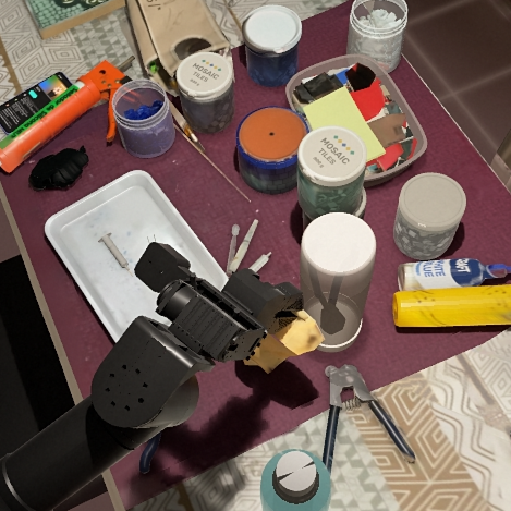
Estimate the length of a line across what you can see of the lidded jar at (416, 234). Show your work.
True span ≈ 9.4 cm
Edges: (393, 229), (450, 242)
Apparent span = √((450 - 393)² + (242 - 229)²) = 58 px
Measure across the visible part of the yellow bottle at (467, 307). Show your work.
True span ≈ 6.1 cm
Edges: (466, 286), (468, 325)
Apparent span = √((468 - 466)² + (325 - 286)²) = 39 px
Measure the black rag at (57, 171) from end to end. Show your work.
True span ≈ 11.7 cm
Edges: (29, 182), (89, 159)
Apparent span = √((89 - 29)² + (182 - 159)²) = 64 px
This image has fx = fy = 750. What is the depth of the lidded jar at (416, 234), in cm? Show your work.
Distance from the camera = focal length × true span / apparent span = 750 × 9.4 / 58 = 121.6 cm
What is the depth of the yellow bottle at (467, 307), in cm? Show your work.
Distance from the camera = focal length × true span / apparent span = 750 × 6.1 / 39 = 117.3 cm
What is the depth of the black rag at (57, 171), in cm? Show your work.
Distance from the camera = focal length × true span / apparent span = 750 × 11.7 / 64 = 137.1 cm
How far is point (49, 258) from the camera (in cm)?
131.2
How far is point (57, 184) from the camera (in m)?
1.363
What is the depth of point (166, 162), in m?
1.388
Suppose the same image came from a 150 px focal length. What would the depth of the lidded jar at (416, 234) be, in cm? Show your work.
Distance from the camera = focal length × true span / apparent span = 150 × 9.4 / 58 = 24.3 cm
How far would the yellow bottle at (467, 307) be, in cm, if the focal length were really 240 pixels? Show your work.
Distance from the camera = focal length × true span / apparent span = 240 × 6.1 / 39 = 37.5 cm
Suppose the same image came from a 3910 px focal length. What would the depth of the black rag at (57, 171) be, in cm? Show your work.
Distance from the camera = focal length × true span / apparent span = 3910 × 11.7 / 64 = 714.8 cm
